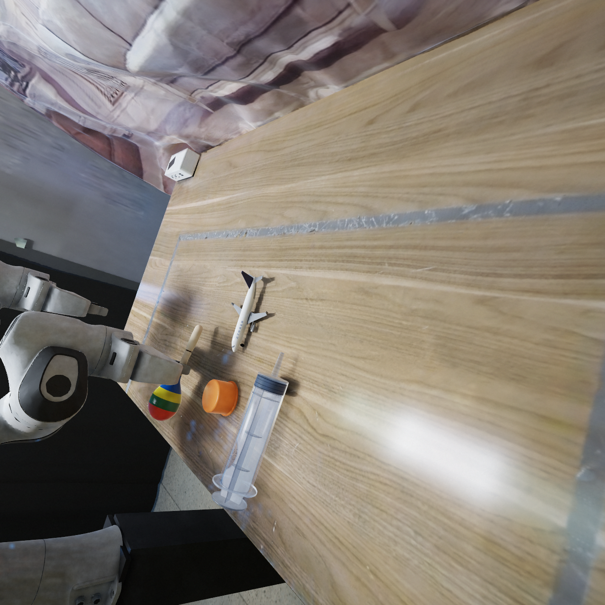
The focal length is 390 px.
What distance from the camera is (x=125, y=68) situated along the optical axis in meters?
0.802

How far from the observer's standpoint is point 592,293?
12.86 inches

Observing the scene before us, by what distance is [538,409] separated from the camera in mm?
332

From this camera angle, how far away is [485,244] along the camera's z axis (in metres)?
0.412

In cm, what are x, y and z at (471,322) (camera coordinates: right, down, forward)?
(17.2, 2.1, 39.8)

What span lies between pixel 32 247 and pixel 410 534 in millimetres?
2348

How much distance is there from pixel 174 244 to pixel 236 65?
23.32 inches

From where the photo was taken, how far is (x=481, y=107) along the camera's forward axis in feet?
1.527

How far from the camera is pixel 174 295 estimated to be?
1.028 metres

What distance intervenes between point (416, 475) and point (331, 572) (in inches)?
6.19

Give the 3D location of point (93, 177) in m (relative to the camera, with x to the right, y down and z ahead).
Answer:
(-1.178, -0.701, 2.197)

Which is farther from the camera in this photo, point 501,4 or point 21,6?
point 21,6

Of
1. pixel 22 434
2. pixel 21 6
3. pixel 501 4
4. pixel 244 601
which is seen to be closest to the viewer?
pixel 501 4

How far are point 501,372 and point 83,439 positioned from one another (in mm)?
2517

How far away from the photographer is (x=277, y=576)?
3.489 ft

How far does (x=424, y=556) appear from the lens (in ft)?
1.204

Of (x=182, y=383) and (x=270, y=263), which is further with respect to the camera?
(x=182, y=383)

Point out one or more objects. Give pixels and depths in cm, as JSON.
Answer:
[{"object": "maraca", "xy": [170, 403], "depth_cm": 73.4}, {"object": "orange cup", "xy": [225, 394], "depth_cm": 65.7}, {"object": "white box", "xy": [185, 165], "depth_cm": 116.6}, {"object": "toy plane", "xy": [250, 297], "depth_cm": 69.4}, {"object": "syringe", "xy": [253, 430], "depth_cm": 54.1}]
